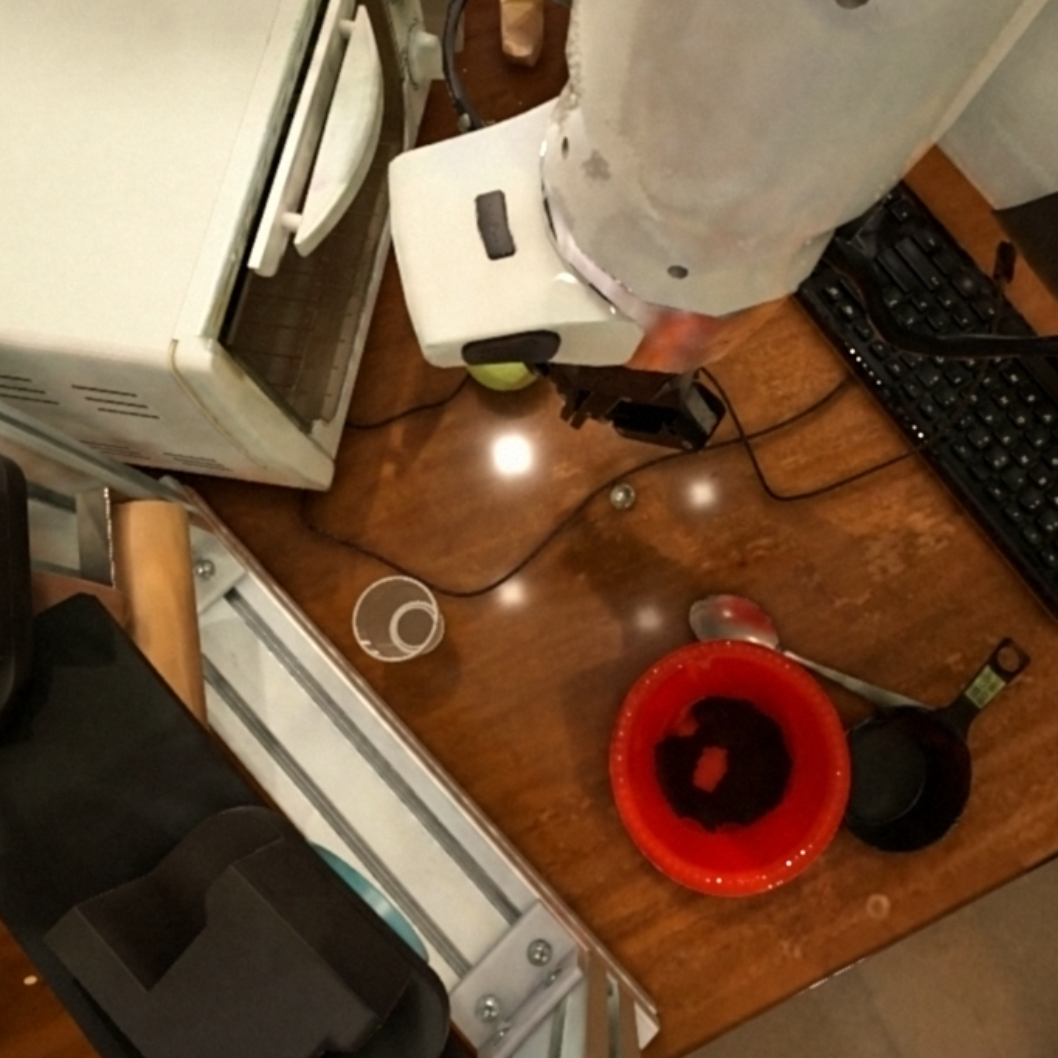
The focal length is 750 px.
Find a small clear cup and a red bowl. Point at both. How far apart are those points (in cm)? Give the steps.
Small clear cup: at (383, 621), depth ≈ 50.6 cm
Red bowl: at (715, 725), depth ≈ 50.5 cm
Difference across the image ≈ 23.4 cm
Depth difference = 50.6 - 50.5 = 0.1 cm
Distance = √(difference across the image² + depth difference²) = √(23.4² + 0.1²) = 23.4 cm
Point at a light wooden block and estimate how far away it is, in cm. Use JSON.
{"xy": [517, 3], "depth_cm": 62.5}
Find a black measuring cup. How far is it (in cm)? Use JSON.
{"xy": [922, 750], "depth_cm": 50.9}
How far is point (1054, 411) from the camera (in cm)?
55.7
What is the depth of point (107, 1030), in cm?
22.2
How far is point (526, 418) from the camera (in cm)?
56.2
